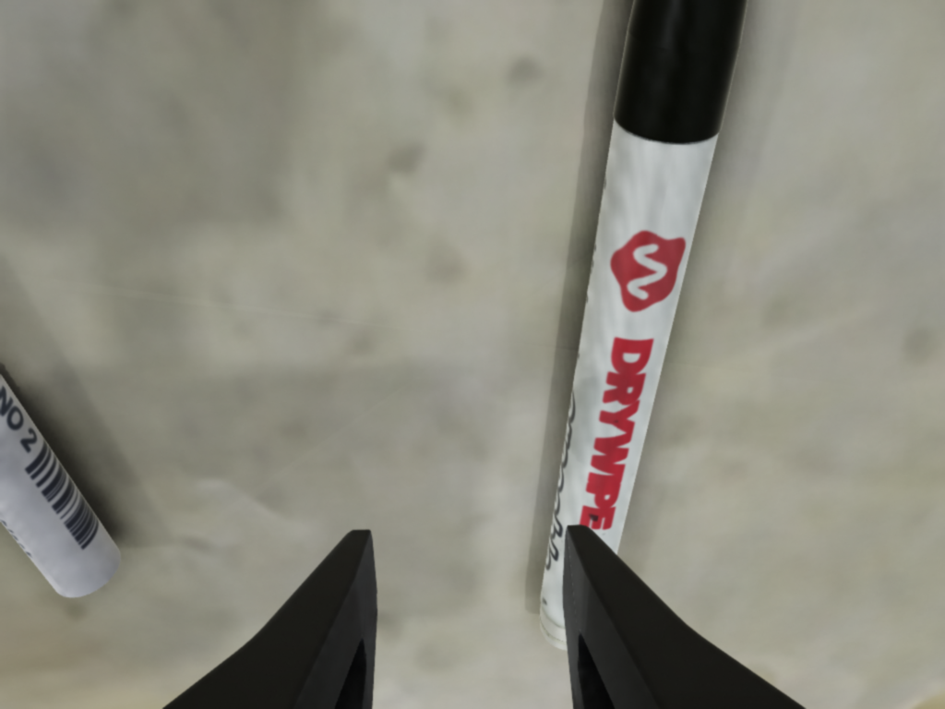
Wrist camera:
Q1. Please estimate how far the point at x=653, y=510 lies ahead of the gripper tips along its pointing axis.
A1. 5.1 cm.

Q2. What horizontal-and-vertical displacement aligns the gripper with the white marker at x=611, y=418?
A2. Right 2.5 cm; up 0.6 cm.

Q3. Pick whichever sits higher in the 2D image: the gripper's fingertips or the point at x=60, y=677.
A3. The gripper's fingertips.

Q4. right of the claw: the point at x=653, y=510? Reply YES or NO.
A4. YES.

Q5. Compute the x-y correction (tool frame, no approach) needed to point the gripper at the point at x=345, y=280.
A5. Left 2.0 cm; up 2.8 cm.

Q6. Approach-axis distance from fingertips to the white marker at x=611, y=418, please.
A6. 2.8 cm.

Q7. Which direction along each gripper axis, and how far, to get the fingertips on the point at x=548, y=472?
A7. Right 1.7 cm; down 2.0 cm; forward 4.8 cm.

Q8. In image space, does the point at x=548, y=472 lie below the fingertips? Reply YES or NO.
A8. NO.

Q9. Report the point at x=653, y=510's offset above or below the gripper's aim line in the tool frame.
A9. Down 3.3 cm.

